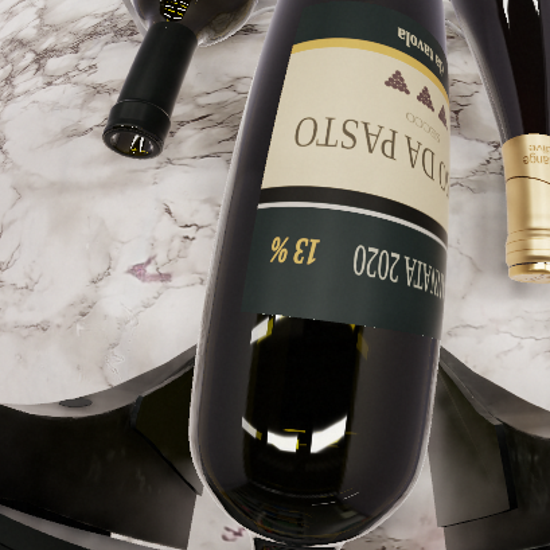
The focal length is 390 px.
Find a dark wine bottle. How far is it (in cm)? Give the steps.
Pixel: (370, 35)
Endpoints: (214, 242), (446, 271)
Span in the image = √((446 - 214)² + (271 - 242)²) = 234 px
Actual span ≈ 6.5 cm
Depth = focal length × actual span / span in the image = 390 × 6.5 / 234 = 10.8 cm
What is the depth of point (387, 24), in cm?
10.1
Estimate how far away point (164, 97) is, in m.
0.145
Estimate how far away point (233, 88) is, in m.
0.205
